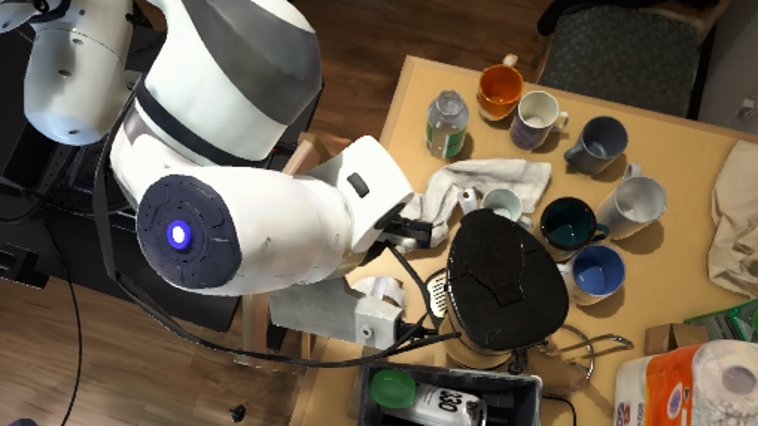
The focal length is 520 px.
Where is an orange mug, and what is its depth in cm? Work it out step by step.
Location: (496, 94)
Endpoints: (481, 77), (520, 96)
Span in the image = sqrt((520 - 481)**2 + (96 - 77)**2) = 43 px
True span ~ 8.9 cm
Distance from the camera = focal length * true span / span in the image = 520 * 8.9 / 43 = 107.6 cm
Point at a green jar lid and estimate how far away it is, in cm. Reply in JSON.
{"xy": [395, 386], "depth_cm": 68.4}
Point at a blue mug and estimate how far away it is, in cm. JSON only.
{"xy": [585, 277], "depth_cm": 102.1}
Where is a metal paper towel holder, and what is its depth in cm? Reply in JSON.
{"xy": [590, 341], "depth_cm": 76.8}
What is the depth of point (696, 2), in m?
1.403
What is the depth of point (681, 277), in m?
1.013
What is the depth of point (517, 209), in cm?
99.8
